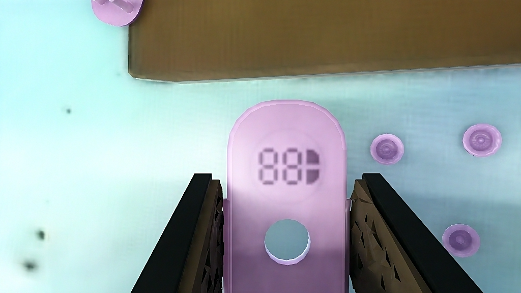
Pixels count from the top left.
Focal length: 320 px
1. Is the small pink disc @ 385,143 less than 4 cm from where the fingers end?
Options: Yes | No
No
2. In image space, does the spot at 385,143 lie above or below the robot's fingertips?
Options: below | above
above
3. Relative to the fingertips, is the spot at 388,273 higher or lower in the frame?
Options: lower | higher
lower
